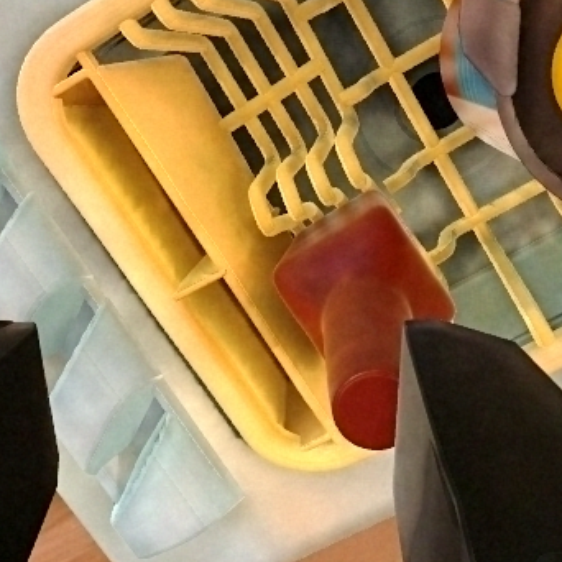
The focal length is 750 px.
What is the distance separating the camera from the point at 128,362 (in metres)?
0.19

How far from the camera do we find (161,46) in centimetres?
18.0

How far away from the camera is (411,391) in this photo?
0.251 ft

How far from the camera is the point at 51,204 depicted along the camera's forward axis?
0.19m

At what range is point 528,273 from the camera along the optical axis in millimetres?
224

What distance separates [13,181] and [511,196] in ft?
0.47

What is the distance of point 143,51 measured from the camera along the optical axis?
0.679 ft

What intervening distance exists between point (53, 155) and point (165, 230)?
0.133ft

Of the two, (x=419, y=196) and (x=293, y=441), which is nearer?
(x=293, y=441)

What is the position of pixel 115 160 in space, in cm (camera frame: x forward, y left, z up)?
(20.0, 4.4, 3.2)

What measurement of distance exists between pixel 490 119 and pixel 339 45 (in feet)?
0.24

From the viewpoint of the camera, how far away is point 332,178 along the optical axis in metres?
0.24

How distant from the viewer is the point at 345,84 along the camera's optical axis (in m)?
0.23

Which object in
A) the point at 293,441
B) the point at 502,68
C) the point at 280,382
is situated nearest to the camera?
the point at 502,68

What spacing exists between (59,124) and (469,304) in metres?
0.13

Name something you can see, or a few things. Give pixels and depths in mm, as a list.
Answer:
- yellow dish rack (201, 229): 182 mm
- reddish-brown bottle (340, 268): 165 mm

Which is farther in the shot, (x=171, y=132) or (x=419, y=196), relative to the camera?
(x=419, y=196)

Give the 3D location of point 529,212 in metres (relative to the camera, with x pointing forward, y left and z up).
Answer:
(0.237, -0.079, 0.022)
